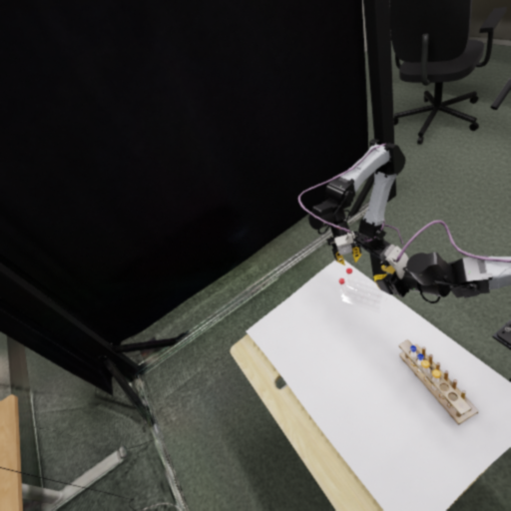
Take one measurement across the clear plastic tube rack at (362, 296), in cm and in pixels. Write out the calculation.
Real size ≈ 10.4 cm
Opposite edges: (359, 306), (368, 280)
Apparent size = √((368 − 359)² + (306 − 280)²) = 28 px
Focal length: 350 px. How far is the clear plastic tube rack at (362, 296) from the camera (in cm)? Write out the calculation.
Distance = focal length × real size / apparent size = 350 × 10.4 / 28 = 130.0 cm
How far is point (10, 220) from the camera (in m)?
1.471
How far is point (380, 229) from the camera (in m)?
1.324
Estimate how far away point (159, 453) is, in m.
1.767
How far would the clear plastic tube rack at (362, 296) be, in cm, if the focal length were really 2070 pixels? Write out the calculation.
Distance = focal length × real size / apparent size = 2070 × 10.4 / 28 = 768.9 cm
